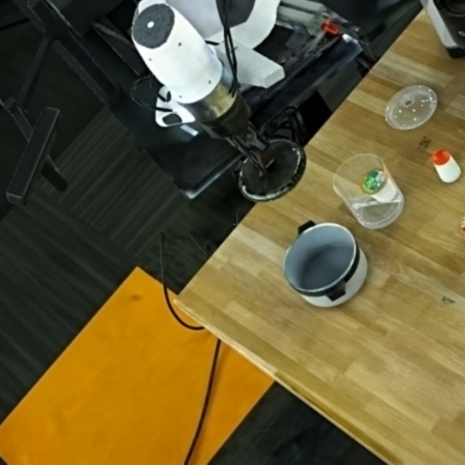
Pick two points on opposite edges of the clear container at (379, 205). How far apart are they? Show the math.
Real size ≈ 12.4 cm
Opposite edges: (347, 159), (390, 223)
Size in pixels = √((390 - 347)² + (223 - 159)²) = 77 px
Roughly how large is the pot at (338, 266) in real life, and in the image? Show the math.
Real size ≈ 13.1 cm
Opposite edges: (307, 301), (344, 227)
Size in pixels = √((344 - 307)² + (301 - 227)²) = 83 px
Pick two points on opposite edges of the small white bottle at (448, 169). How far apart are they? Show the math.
Real size ≈ 3.3 cm
Opposite edges: (439, 175), (457, 164)
Size in pixels = √((457 - 439)² + (175 - 164)²) = 21 px
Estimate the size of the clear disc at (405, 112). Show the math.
Real size ≈ 9.4 cm
Opposite edges: (392, 126), (429, 88)
Size in pixels = √((429 - 392)² + (126 - 88)²) = 53 px
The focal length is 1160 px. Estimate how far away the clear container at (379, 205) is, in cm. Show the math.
Depth = focal length × real size / size in pixels = 1160 × 12.4 / 77 = 186.8 cm
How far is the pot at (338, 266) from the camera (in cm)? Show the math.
Depth = focal length × real size / size in pixels = 1160 × 13.1 / 83 = 183.1 cm
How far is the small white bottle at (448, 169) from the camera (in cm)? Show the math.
Depth = focal length × real size / size in pixels = 1160 × 3.3 / 21 = 182.3 cm
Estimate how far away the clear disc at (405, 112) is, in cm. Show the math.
Depth = focal length × real size / size in pixels = 1160 × 9.4 / 53 = 205.7 cm
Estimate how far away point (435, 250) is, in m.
1.804
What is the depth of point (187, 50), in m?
1.627
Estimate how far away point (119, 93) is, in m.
2.344
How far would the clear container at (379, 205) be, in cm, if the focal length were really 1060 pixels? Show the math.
Depth = focal length × real size / size in pixels = 1060 × 12.4 / 77 = 170.7 cm
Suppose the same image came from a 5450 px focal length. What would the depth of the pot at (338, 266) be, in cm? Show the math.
Depth = focal length × real size / size in pixels = 5450 × 13.1 / 83 = 860.2 cm
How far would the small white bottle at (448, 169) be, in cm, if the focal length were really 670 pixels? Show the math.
Depth = focal length × real size / size in pixels = 670 × 3.3 / 21 = 105.3 cm
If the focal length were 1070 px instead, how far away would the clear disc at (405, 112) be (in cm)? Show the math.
Depth = focal length × real size / size in pixels = 1070 × 9.4 / 53 = 189.8 cm
